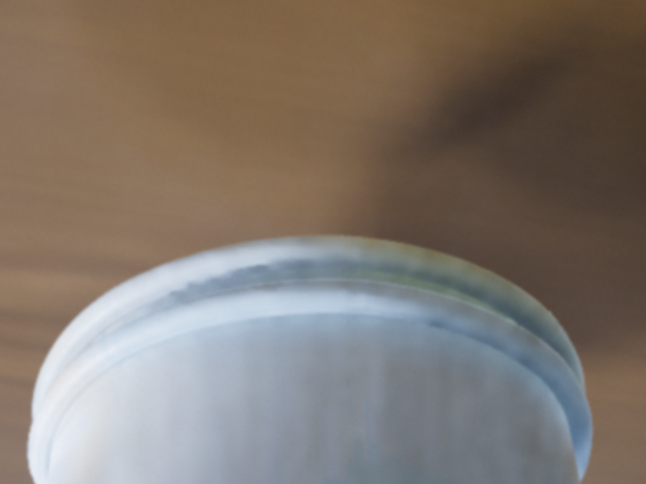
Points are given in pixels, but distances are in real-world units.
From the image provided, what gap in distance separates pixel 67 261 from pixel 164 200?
1.9 centimetres

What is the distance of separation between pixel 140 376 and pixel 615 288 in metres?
0.084

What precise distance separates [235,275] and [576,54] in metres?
0.053

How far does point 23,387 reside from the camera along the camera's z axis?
0.485 ft

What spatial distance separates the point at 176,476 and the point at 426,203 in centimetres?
6.2

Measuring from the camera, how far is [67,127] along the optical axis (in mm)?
110

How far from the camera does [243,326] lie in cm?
8.0

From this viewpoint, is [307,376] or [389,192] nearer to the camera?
[307,376]

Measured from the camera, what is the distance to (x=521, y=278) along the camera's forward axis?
13.4cm

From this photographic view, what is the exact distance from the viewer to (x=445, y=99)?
0.361 ft

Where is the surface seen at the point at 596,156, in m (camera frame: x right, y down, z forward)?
(0.037, -0.012, 0.118)

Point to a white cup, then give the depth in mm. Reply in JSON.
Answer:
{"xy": [281, 397], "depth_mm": 74}

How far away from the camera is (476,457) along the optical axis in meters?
0.074

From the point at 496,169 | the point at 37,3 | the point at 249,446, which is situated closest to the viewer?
the point at 249,446

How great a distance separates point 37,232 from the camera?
0.123 m

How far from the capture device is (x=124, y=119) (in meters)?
0.110

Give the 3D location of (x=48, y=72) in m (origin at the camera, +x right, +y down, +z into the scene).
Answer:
(-0.033, -0.021, 0.104)

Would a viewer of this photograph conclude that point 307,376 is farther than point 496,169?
No
